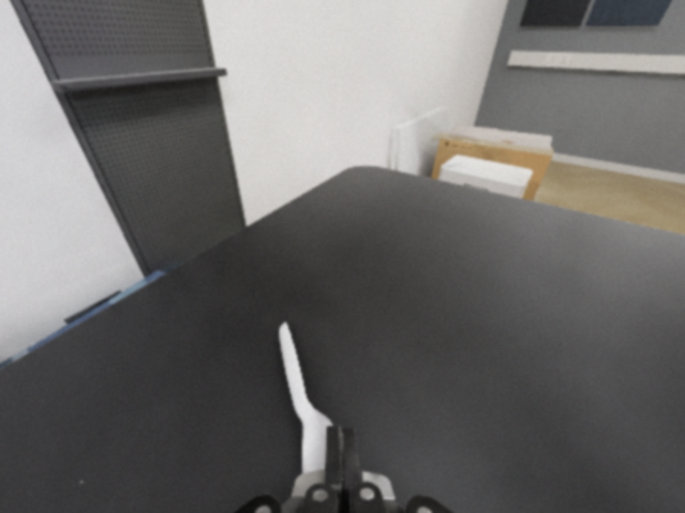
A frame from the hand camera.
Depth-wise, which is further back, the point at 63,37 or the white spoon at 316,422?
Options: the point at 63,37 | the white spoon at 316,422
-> the point at 63,37
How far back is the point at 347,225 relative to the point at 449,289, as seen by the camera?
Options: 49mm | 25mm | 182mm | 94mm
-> 94mm
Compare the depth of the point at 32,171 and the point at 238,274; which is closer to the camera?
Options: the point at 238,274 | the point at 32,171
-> the point at 238,274
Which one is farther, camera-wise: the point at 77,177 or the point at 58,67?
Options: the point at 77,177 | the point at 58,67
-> the point at 77,177
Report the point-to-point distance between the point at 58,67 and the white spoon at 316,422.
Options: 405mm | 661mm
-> 661mm
